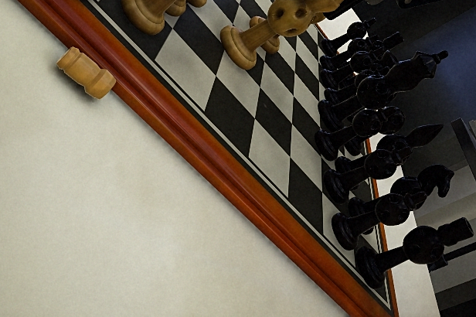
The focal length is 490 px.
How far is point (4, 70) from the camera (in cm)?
18.8
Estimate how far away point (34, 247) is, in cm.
16.2
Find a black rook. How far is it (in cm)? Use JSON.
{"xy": [430, 245], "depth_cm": 32.3}
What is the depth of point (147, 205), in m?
0.216
